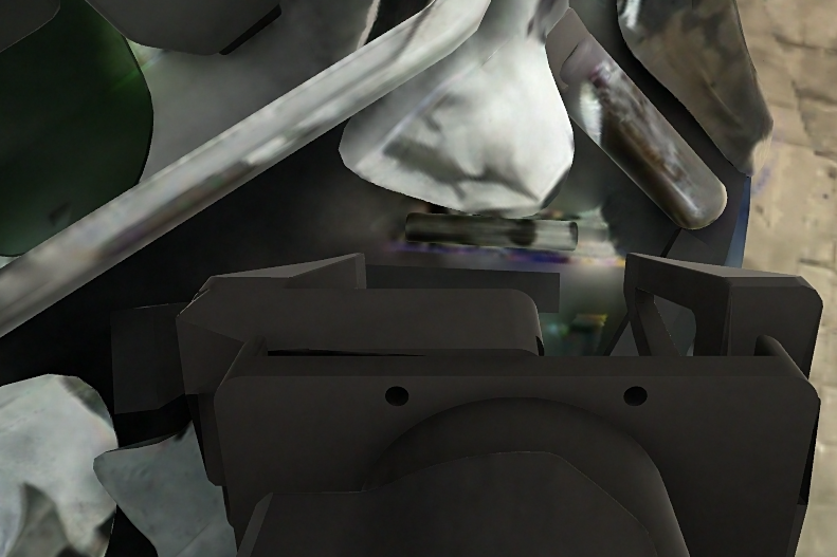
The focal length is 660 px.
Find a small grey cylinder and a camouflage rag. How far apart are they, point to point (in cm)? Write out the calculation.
Small grey cylinder: pixel (509, 228), depth ~ 25.2 cm
Camouflage rag: pixel (702, 20), depth ~ 29.6 cm
Difference across the image ~ 12.7 cm
Depth difference = 29.6 - 25.2 = 4.4 cm
Total distance = sqrt(difference across the image**2 + depth difference**2) = sqrt(12.7**2 + 4.4**2) = 13.4 cm
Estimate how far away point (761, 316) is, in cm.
13.9
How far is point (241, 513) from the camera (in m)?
0.119
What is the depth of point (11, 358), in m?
0.266
